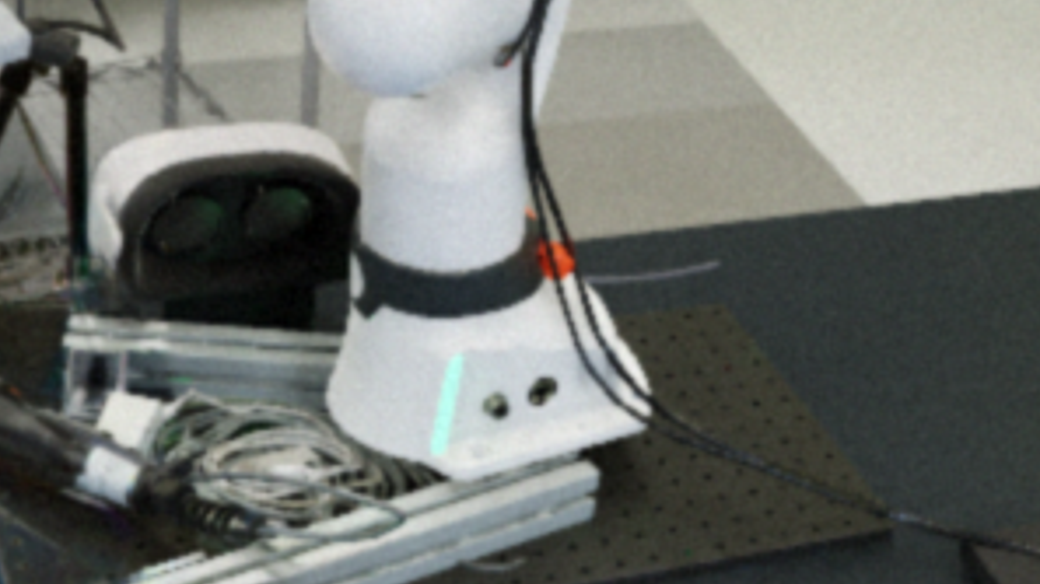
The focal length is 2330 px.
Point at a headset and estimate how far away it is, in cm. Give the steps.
Pixel: (208, 197)
Edge pixels: (213, 125), (233, 293)
Size in the image = sqrt((233 - 213)^2 + (293 - 125)^2) = 169 px
Physical size ≈ 12.5 cm
Depth = focal length * physical size / size in the image = 2330 * 12.5 / 169 = 172.3 cm
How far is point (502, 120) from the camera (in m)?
1.50
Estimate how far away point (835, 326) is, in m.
1.91
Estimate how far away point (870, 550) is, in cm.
164.4
